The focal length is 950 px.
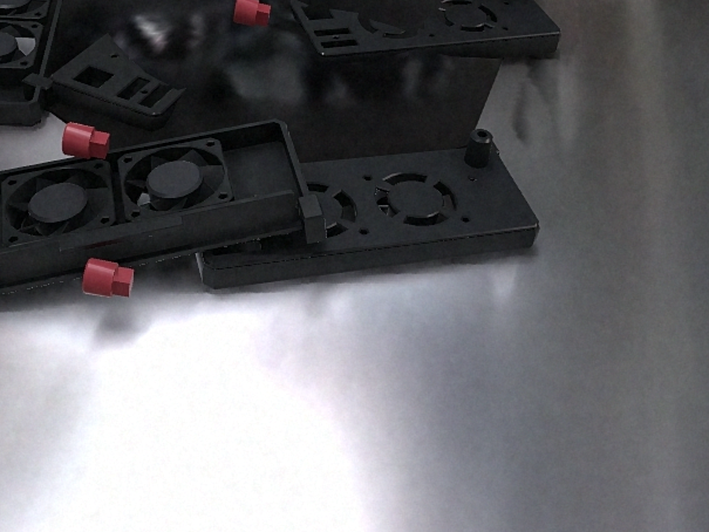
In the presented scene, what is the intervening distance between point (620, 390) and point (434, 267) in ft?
0.291

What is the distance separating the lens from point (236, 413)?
32.2 cm

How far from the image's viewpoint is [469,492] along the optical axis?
12.07 inches

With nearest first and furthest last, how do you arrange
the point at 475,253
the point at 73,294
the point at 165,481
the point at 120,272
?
the point at 165,481
the point at 120,272
the point at 73,294
the point at 475,253

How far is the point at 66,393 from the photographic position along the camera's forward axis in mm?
323

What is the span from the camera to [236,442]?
1.029 ft

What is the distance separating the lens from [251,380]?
333 millimetres

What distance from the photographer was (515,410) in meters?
0.333

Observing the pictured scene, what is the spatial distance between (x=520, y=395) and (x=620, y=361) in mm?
45

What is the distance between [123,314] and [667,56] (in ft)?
1.115

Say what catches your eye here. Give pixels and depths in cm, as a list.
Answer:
- housing (431, 207): 38.6 cm

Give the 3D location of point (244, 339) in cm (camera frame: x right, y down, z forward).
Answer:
(-3.9, 2.6, 34.6)

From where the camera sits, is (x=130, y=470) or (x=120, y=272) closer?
(x=130, y=470)

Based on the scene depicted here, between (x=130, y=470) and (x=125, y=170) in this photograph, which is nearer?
(x=130, y=470)

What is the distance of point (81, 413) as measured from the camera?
0.317m

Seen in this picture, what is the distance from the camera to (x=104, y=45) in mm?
451

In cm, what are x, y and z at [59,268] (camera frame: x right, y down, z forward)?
(-10.3, 0.1, 34.3)
